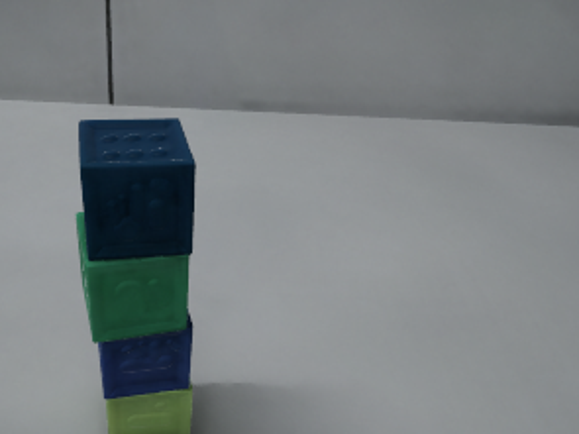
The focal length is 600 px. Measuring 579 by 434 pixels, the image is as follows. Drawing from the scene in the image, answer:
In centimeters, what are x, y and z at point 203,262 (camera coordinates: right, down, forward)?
(-8.6, 4.5, 57.4)

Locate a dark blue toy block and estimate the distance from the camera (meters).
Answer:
(148, 197), 0.280 meters

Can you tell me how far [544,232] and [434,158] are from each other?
19.3cm

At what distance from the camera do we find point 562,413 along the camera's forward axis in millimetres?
476

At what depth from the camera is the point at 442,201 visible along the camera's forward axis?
29.50 inches

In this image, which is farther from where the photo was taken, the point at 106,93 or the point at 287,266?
the point at 106,93

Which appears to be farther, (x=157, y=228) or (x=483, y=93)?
(x=483, y=93)

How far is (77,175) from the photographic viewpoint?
687 millimetres

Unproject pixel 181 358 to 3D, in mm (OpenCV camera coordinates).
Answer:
(-66, 85, 349)

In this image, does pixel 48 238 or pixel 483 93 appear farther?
pixel 483 93

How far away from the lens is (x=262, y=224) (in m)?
0.65

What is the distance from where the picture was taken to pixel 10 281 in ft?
1.66

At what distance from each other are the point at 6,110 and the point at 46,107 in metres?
0.06

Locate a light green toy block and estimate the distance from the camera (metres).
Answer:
[171, 407], 0.370 metres

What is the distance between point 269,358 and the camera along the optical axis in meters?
0.48

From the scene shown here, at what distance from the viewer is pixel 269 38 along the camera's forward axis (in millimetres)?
877

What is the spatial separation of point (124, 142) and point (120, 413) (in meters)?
0.18

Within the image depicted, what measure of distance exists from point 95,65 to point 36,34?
91mm

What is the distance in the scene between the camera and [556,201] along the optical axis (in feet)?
2.58
